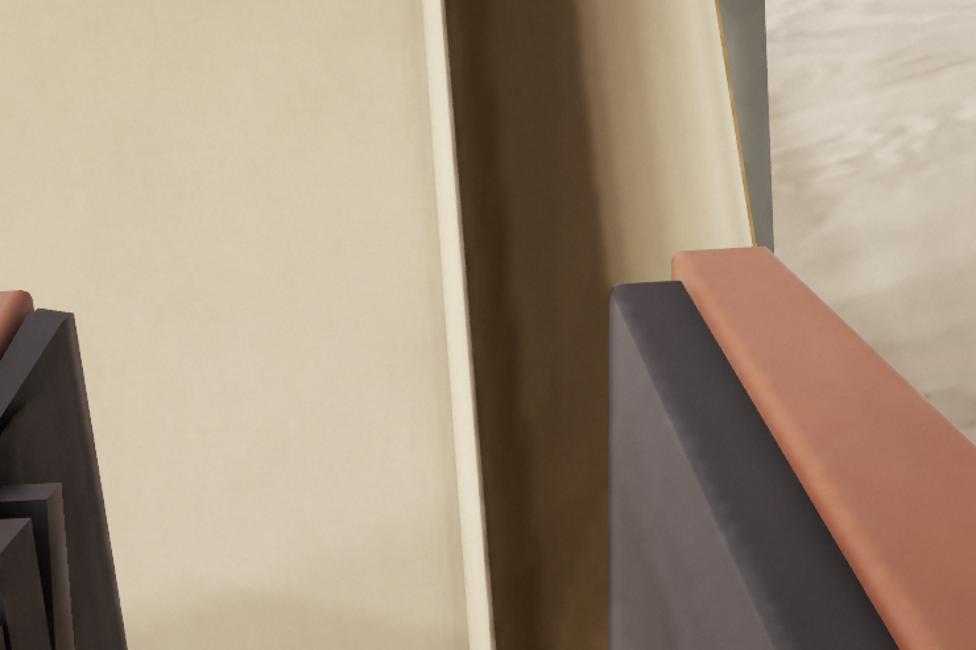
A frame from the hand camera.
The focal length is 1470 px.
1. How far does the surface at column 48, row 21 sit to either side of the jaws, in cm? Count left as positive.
+4.7
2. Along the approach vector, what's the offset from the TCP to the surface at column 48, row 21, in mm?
162
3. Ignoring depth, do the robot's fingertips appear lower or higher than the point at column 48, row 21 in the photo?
lower
